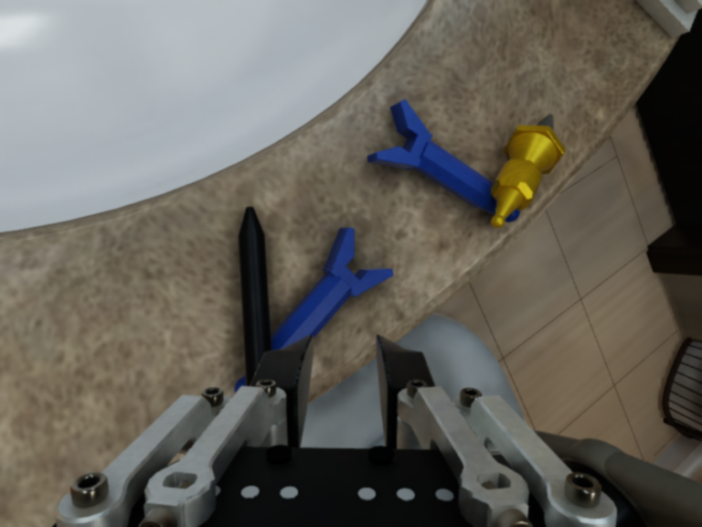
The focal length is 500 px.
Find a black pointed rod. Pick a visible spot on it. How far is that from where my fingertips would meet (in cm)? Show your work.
Where the fingertips would meet: at (345, 342), depth ~ 19.5 cm
Black pointed rod: at (251, 271), depth ~ 23.2 cm
Forward = object depth - fingertip depth = 23.2 - 19.5 = 3.7 cm
Right of the fingertips ~ -4.4 cm
Down from the fingertips ~ -2.7 cm
Straight-line distance = sqrt(forward**2 + right**2 + down**2) = sqrt(3.7**2 + (-4.4)**2 + (-2.7)**2) = 6.4 cm
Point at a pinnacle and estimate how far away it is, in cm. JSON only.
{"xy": [525, 143], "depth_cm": 28.1}
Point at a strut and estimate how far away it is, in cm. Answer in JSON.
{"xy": [331, 300], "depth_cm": 24.7}
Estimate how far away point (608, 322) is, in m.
1.452
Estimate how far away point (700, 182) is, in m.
1.391
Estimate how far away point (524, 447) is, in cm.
9.2
